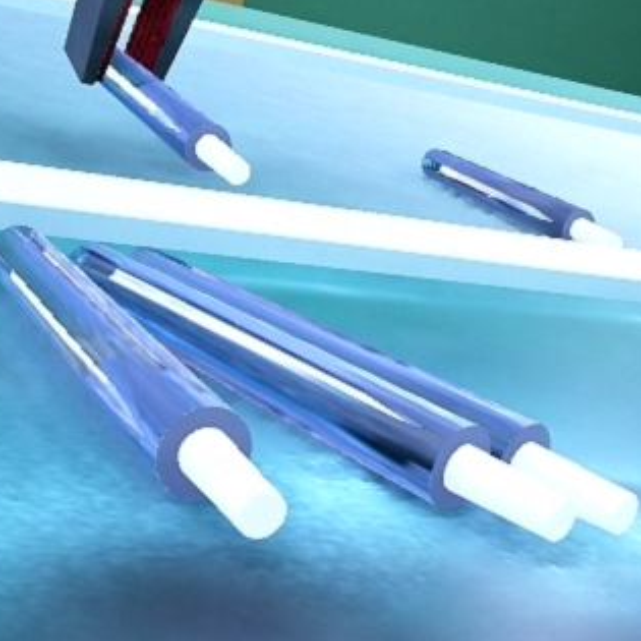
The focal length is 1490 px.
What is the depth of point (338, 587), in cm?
22.0
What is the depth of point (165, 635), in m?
0.192
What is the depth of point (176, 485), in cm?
23.3
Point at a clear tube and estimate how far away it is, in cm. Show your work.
Pixel: (155, 420)
Edges: (104, 408), (170, 354)
Apparent span = sqrt((170 - 104)^2 + (408 - 354)^2) = 85 px
Physical span ≈ 1.4 cm
Depth = focal length * physical span / apparent span = 1490 * 1.4 / 85 = 24.5 cm
